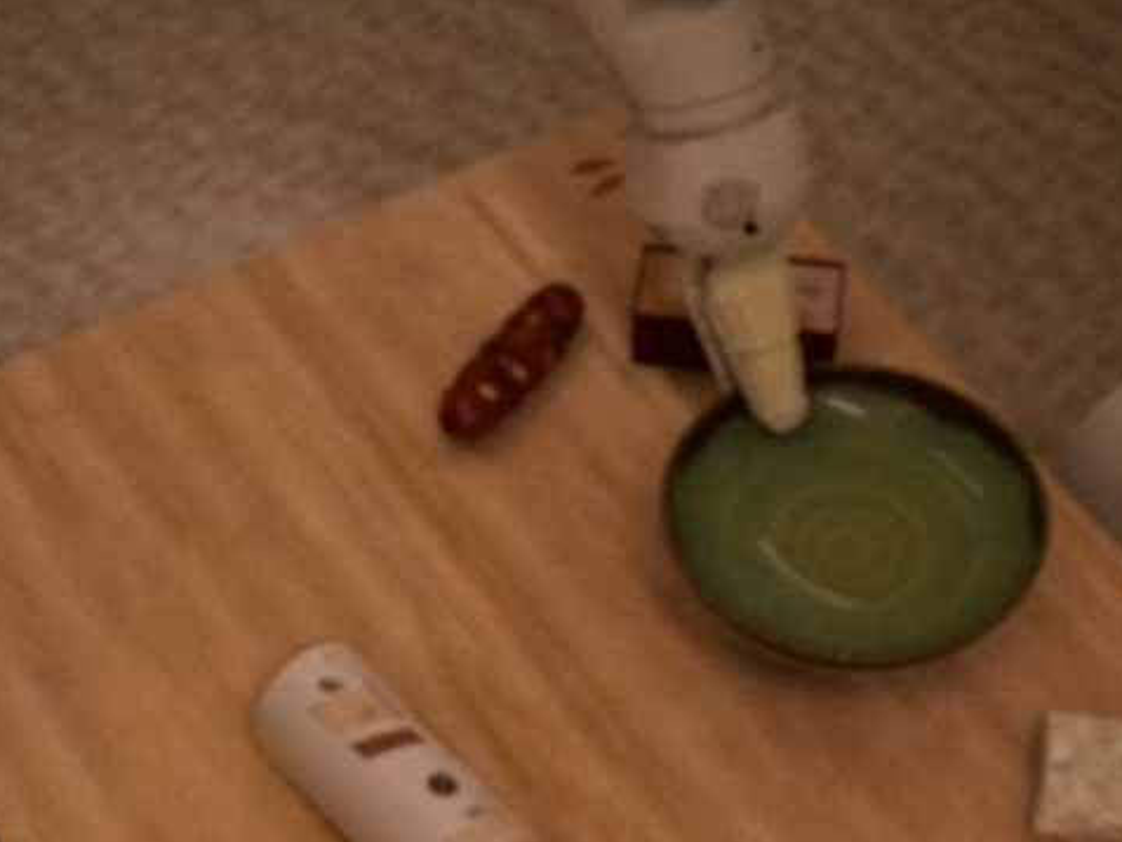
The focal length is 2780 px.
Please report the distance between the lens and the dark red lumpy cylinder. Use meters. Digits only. 1.59
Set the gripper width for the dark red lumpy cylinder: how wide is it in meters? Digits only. 0.04
